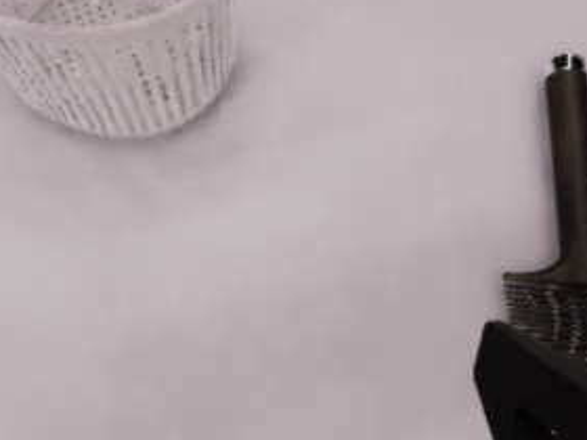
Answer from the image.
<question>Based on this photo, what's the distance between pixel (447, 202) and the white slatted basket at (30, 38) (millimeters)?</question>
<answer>202 millimeters or so.</answer>
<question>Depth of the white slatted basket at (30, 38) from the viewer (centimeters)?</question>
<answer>Maybe 20.7 centimeters.</answer>
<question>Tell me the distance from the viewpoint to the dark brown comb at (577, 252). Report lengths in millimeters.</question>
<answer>It's roughly 266 millimeters from the lens.</answer>
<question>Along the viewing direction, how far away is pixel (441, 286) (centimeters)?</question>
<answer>The camera is 27.4 centimeters from pixel (441, 286).</answer>
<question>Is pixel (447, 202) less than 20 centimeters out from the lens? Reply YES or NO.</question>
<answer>NO</answer>
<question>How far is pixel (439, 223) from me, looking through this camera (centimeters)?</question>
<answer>Its depth is about 28.3 centimeters.</answer>
